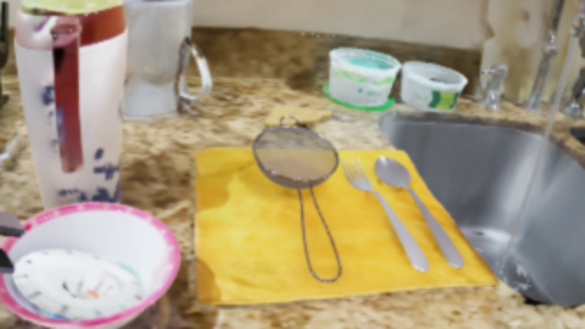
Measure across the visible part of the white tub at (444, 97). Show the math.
Real size: about 9.8 cm
Edges: (401, 80), (458, 94)
Apparent size = sqrt((458 - 401)^2 + (94 - 80)^2) = 59 px
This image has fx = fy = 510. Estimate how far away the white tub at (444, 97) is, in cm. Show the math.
Depth = focal length * real size / apparent size = 510 * 9.8 / 59 = 84.7 cm
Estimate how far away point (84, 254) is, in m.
0.372
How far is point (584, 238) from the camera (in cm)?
78.3
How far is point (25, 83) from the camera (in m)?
0.344
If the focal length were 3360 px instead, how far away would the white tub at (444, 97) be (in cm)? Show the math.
Depth = focal length * real size / apparent size = 3360 * 9.8 / 59 = 558.1 cm
